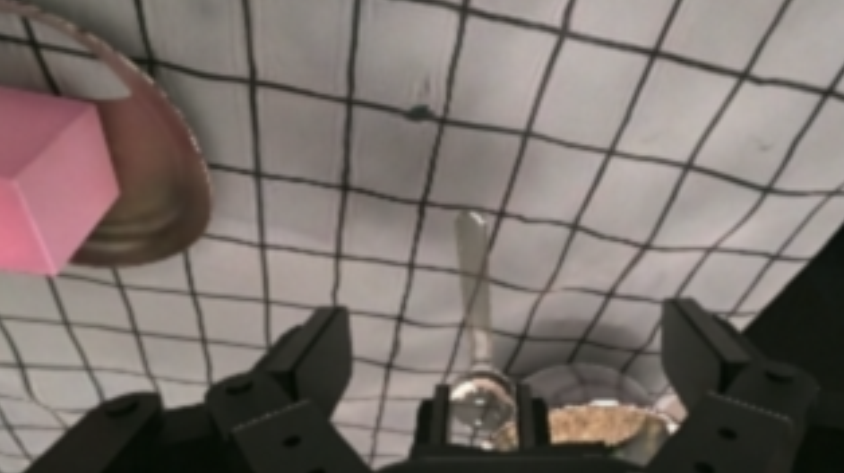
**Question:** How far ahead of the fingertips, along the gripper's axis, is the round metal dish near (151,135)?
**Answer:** 0.082 meters in the pointing direction.

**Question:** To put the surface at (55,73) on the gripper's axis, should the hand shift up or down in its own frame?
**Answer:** Shift up.

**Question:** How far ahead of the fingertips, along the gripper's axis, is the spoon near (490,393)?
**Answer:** 0.078 meters in the pointing direction.

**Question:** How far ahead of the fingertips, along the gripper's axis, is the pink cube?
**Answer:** 0.032 meters in the pointing direction.

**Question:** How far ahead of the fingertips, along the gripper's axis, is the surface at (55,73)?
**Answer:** 0.065 meters in the pointing direction.

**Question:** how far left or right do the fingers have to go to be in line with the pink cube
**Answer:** Something like 0.164 meters to the left.

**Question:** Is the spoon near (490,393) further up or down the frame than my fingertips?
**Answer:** The spoon near (490,393) is further down in the frame.

